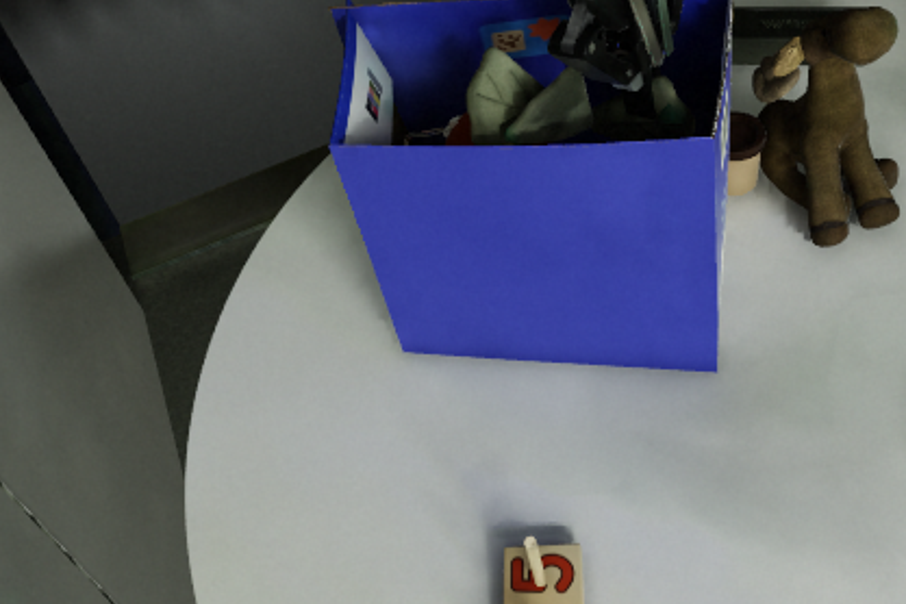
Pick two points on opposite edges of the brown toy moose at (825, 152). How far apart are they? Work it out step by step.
Physical size ≈ 17.6 cm
Endpoints: (825, 15), (825, 247)
Size in pixels = 247 - 15 = 232 px
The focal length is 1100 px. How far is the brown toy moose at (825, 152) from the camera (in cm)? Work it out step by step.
Depth = focal length · physical size / size in pixels = 1100 · 17.6 / 232 = 83.4 cm
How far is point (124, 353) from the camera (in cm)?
202.2
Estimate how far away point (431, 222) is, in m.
0.72
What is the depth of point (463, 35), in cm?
78.1
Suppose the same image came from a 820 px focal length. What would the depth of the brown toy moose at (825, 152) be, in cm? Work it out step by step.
Depth = focal length · physical size / size in pixels = 820 · 17.6 / 232 = 62.2 cm
